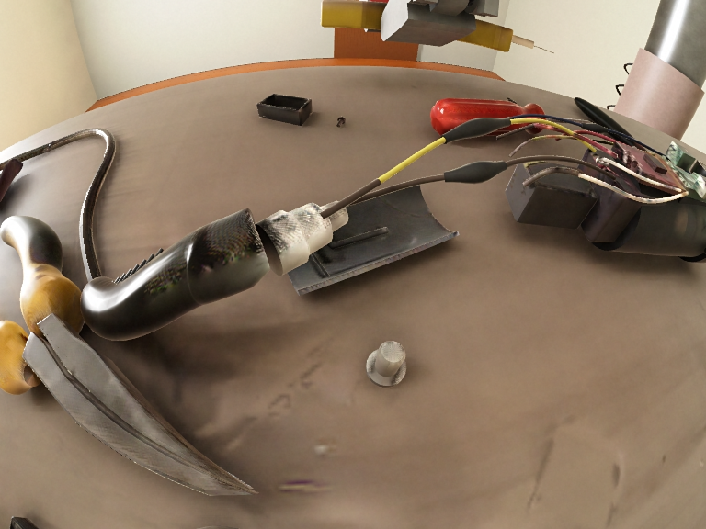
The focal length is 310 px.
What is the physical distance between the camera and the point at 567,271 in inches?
3.77

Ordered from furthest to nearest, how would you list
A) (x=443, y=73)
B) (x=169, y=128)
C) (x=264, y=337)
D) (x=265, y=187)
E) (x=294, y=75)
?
(x=443, y=73) → (x=294, y=75) → (x=169, y=128) → (x=265, y=187) → (x=264, y=337)

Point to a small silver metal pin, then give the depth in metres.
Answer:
(392, 365), 0.063 metres

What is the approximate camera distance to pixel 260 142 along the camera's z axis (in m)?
0.134

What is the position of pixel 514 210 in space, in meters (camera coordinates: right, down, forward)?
(0.055, -0.018, 0.096)

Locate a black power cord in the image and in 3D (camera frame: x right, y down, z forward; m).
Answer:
[239,267], at (-0.019, 0.001, 0.049)

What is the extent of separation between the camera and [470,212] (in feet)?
0.362

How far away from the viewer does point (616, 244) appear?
3.50 inches

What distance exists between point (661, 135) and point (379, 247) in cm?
48.1

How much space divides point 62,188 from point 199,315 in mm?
133

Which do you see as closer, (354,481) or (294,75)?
(354,481)

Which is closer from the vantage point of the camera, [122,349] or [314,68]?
[122,349]

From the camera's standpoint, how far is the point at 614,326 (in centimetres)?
8.2

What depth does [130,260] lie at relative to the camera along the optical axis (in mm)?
90

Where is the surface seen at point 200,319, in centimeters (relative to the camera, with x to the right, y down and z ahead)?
(-4.2, 1.5, 7.9)

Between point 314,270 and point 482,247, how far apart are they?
56 mm

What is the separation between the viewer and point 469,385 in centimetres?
7.1

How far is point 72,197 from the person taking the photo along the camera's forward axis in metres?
0.110

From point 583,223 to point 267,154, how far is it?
5.17 inches
